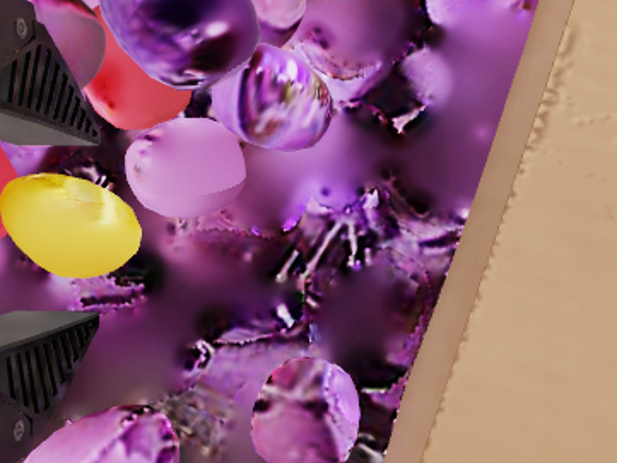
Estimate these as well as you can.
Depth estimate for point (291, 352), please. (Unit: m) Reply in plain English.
Measured from the camera, point (291, 352) is 0.228 m away.

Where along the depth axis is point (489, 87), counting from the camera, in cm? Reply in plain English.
The z-distance from the camera to point (489, 87) is 23.4 cm.

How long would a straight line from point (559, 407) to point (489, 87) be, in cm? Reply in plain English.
The real-world distance between point (559, 407) and point (489, 87) is approximately 13.0 cm.

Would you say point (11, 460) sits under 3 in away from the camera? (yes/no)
no

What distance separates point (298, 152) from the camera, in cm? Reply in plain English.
Point (298, 152) is at a depth of 23.2 cm.

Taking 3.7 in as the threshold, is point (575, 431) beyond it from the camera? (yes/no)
yes

